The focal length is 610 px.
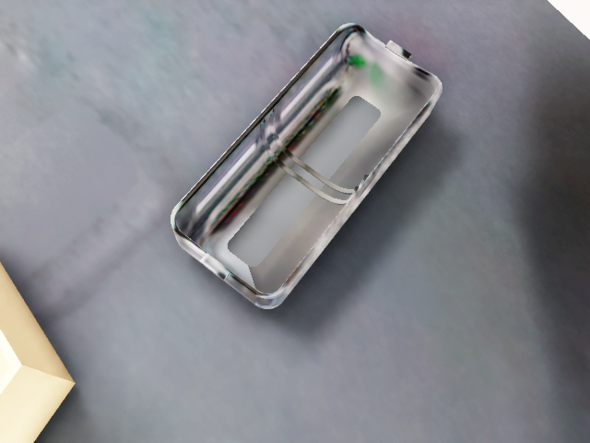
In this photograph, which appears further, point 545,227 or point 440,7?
point 440,7

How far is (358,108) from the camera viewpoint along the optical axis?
249mm

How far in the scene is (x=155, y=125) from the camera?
243 millimetres

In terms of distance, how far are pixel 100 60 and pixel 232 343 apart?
0.426 feet

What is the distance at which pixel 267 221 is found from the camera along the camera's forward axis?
22.9cm

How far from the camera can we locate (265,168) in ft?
0.77

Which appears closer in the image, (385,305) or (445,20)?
(385,305)

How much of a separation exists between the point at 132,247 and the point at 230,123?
64 millimetres

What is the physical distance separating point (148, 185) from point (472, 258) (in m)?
0.13

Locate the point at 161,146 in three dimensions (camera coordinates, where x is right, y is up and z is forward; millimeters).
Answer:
(-53, 30, 240)

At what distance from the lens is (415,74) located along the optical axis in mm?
233

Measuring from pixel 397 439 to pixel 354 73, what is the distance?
5.64 inches

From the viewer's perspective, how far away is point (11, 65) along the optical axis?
0.811 feet

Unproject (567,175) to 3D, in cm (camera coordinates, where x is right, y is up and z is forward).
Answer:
(11.2, 1.9, 24.9)

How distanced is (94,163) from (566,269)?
187 millimetres

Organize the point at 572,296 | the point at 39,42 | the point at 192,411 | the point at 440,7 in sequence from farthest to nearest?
the point at 440,7 → the point at 39,42 → the point at 572,296 → the point at 192,411

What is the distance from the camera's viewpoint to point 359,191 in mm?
209

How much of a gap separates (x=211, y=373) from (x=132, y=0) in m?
0.16

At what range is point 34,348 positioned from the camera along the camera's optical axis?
0.18 m

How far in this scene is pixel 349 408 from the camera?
0.21 meters

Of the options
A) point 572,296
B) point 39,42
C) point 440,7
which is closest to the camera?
point 572,296

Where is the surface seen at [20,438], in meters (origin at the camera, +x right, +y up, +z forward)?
(-0.084, -0.067, 0.186)

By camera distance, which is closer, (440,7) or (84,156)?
(84,156)
